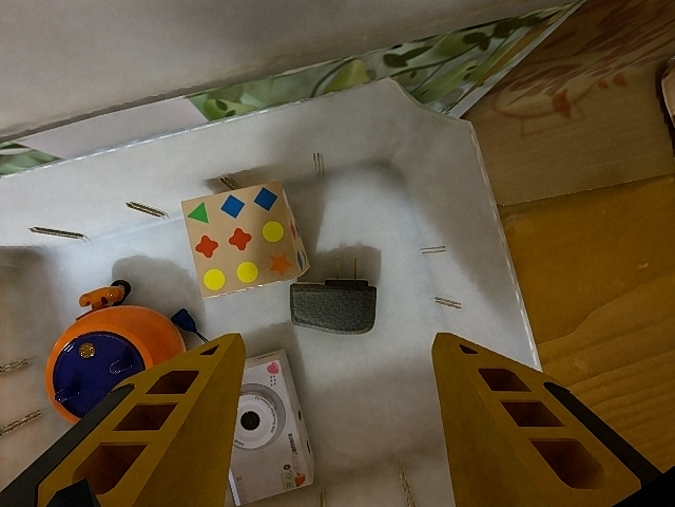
Looking at the puzzle cube, how wide is it?
About 60 mm
I'd like to know the distance between the dark grey charger plug located at (x=358, y=317) and the puzzle cube located at (x=224, y=235).
About 99 mm
How far back from the lens is the puzzle cube?
About 147 mm
